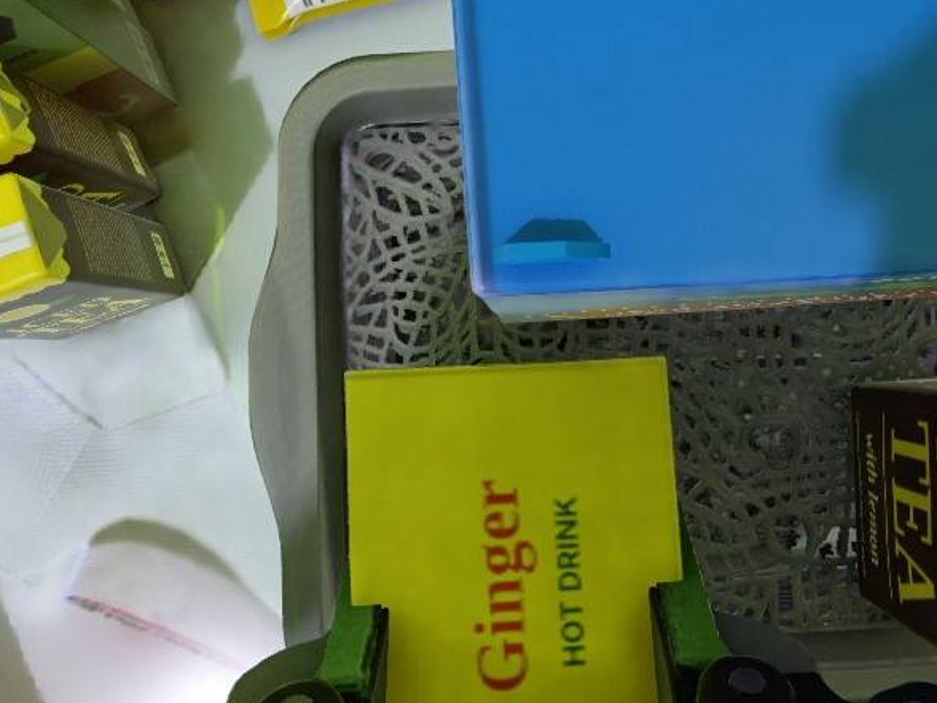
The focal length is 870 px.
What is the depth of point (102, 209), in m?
0.35
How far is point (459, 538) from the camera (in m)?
0.13
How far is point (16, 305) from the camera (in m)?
0.31
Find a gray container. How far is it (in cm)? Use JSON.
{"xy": [292, 345], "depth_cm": 24.2}
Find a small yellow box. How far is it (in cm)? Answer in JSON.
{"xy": [574, 514], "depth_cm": 13.0}
